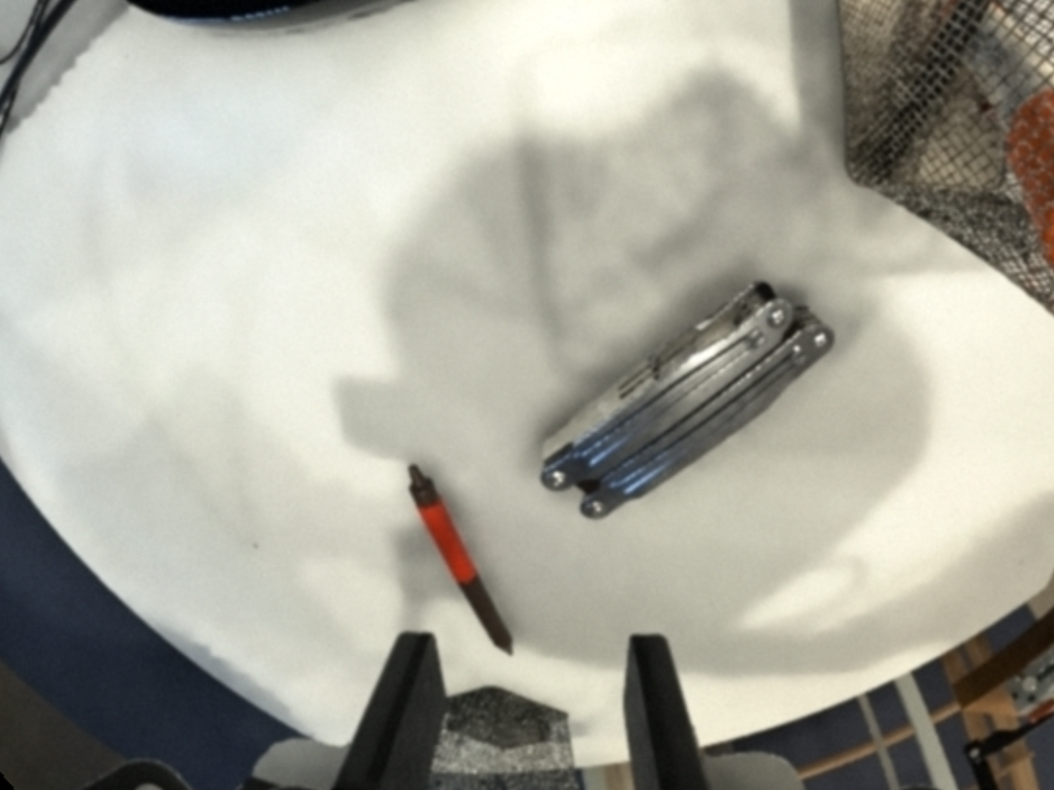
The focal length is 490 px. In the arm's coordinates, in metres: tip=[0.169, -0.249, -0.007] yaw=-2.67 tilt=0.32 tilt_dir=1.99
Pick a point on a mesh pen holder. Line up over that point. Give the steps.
Mesh pen holder: pixel (977, 150)
Spot straight below the gripper: (549, 408)
Offset right in the image: about 0.140 m
Offset up in the image: about 0.095 m
Image right, in the arm's axes = (cos(yaw), sin(yaw)) = (cos(-2.67), sin(-2.67)) = (-0.891, -0.454)
Image up, in the arm's axes = (-sin(yaw), cos(yaw)) = (0.454, -0.891)
Move = offset right * image right + offset up * image up = 0.140 * (-0.891, -0.454) + 0.095 * (0.454, -0.891) = (-0.082, -0.148) m
Target = tip + move = (0.169, -0.249) + (-0.082, -0.148) = (0.087, -0.397) m
Length of the move = sqrt((-0.082)^2 + (-0.148)^2) = 0.169 m
Lined up already (within 0.02 m)? 0.169 >= 0.02, so no
